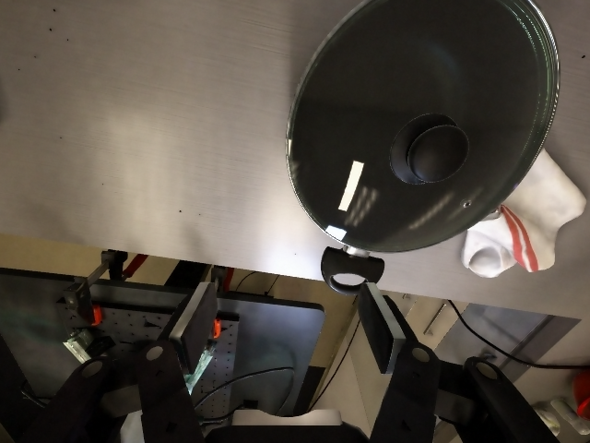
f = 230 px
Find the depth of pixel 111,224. 366 mm
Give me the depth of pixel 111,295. 378 mm
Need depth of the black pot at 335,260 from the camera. 288 mm
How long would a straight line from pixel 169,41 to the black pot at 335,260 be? 331 mm
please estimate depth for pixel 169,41 263 mm
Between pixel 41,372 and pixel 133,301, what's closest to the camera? Pixel 133,301
